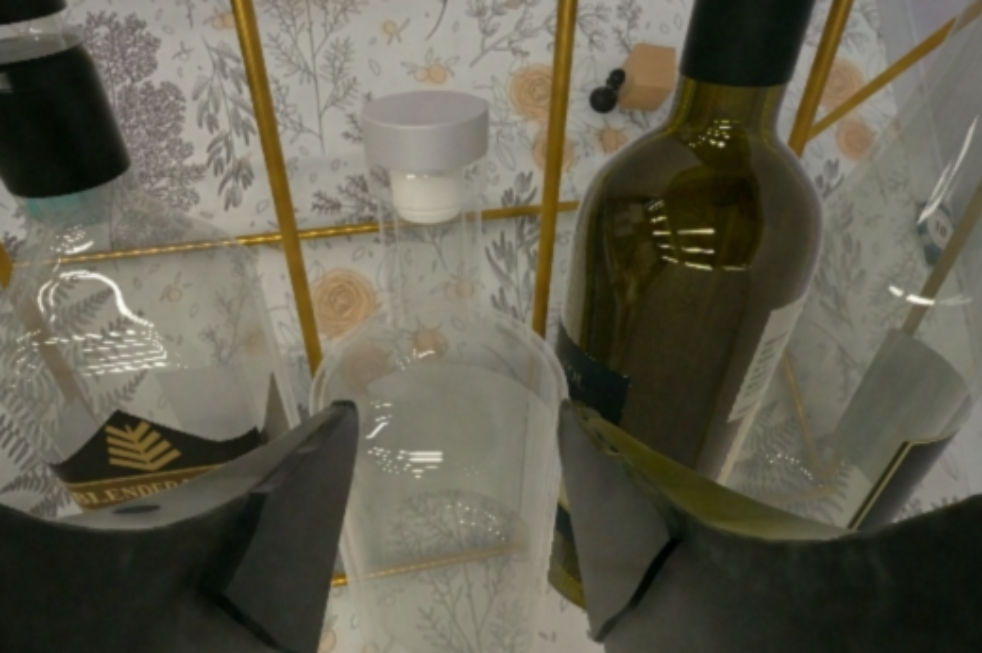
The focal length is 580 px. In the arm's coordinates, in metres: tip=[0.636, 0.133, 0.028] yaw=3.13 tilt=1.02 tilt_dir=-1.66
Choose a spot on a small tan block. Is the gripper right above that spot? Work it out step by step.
Small tan block: at (656, 82)
Where the gripper would land: (448, 400)
Gap right in the picture ≈ 0.135 m
Gap up in the picture ≈ 0.196 m
Picture right, in the arm's axes = (cos(yaw), sin(yaw)) = (cos(3.13), sin(3.13)) = (-1.000, 0.012)
Picture up, in the arm's axes = (-sin(yaw), cos(yaw)) = (-0.012, -1.000)
Move = gap right × picture right + gap up × picture up = 0.135 × (-1.000, 0.012) + 0.196 × (-0.012, -1.000) = (-0.137, -0.194) m
Goal = tip + move = (0.636, 0.133) + (-0.137, -0.194) = (0.499, -0.061) m
Length of the move = √((-0.137)² + (-0.194)²) = 0.237 m
Lined up (within 0.02 m)? 0.237 ≥ 0.02, so no
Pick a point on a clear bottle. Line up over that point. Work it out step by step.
Clear bottle: at (138, 329)
Where the gripper would land: (448, 400)
Gap right in the picture ≈ -0.080 m
Gap up in the picture ≈ 0.017 m
Picture right, in the arm's axes = (cos(yaw), sin(yaw)) = (cos(3.13), sin(3.13)) = (-1.000, 0.012)
Picture up, in the arm's axes = (-sin(yaw), cos(yaw)) = (-0.012, -1.000)
Move = gap right × picture right + gap up × picture up = -0.080 × (-1.000, 0.012) + 0.017 × (-0.012, -1.000) = (0.080, -0.018) m
Goal = tip + move = (0.636, 0.133) + (0.080, -0.018) = (0.716, 0.115) m
Length of the move = √(0.080² + (-0.018)²) = 0.082 m
Lined up before moving (within 0.02 m)? 0.082 ≥ 0.02, so no
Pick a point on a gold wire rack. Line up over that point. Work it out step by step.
Gold wire rack: at (0, 265)
Where the gripper would land: (448, 400)
Gap right in the picture ≈ -0.132 m
Gap up in the picture ≈ 0.039 m
Picture right, in the arm's axes = (cos(yaw), sin(yaw)) = (cos(3.13), sin(3.13)) = (-1.000, 0.012)
Picture up, in the arm's axes = (-sin(yaw), cos(yaw)) = (-0.012, -1.000)
Move = gap right × picture right + gap up × picture up = -0.132 × (-1.000, 0.012) + 0.039 × (-0.012, -1.000) = (0.132, -0.041) m
Goal = tip + move = (0.636, 0.133) + (0.132, -0.041) = (0.768, 0.092) m
Length of the move = √(0.132² + (-0.041)²) = 0.138 m
Lined up before moving (within 0.02 m)? 0.138 ≥ 0.02, so no
